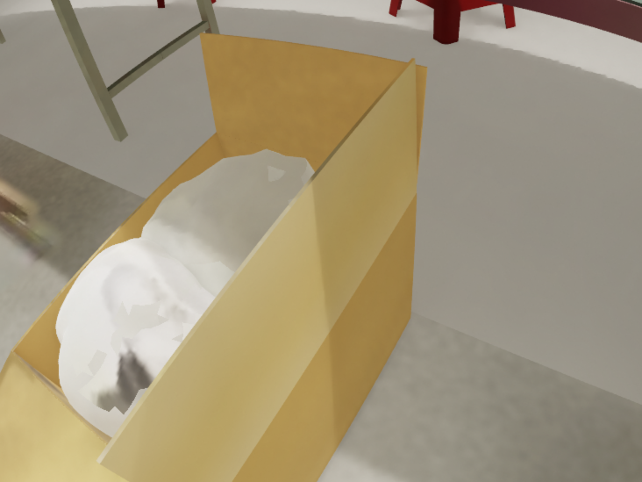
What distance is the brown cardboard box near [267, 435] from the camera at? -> 18.8 inches.
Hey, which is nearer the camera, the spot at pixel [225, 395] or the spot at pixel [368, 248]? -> The spot at pixel [225, 395].
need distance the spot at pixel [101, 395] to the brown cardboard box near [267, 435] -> 8.5 inches.
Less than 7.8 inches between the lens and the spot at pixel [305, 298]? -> No.
